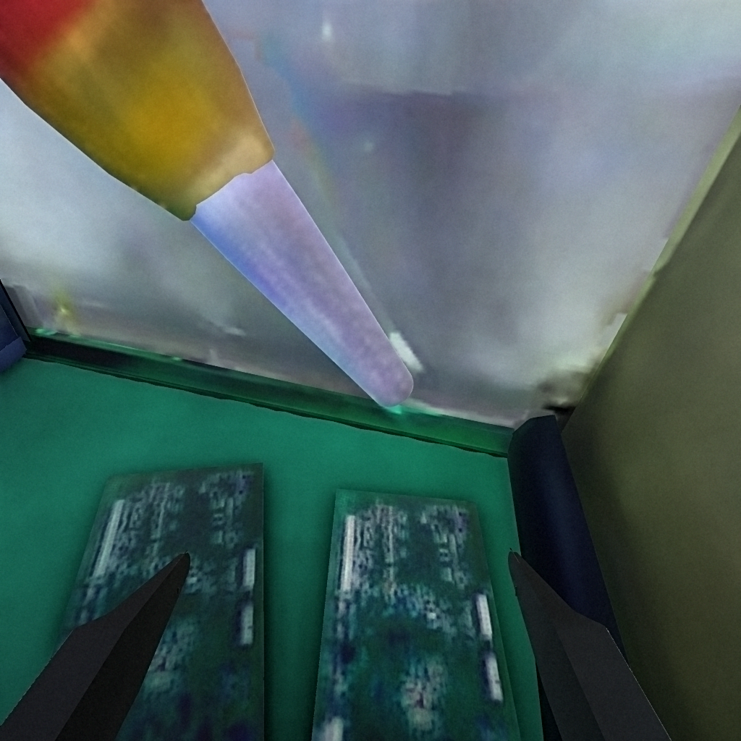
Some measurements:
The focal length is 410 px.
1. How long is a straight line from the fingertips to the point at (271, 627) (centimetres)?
~12.9 cm.
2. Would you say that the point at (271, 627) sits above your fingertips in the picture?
No.
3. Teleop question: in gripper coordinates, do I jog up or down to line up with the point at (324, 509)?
Down.
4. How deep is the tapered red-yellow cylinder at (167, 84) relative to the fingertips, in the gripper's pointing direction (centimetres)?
~2.0 cm.
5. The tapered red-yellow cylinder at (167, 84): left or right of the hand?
Left.
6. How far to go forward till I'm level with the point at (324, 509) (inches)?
~4.8 in.
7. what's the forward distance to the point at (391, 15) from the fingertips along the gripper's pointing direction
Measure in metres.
~0.143 m.
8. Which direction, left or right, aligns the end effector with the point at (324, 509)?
Left.
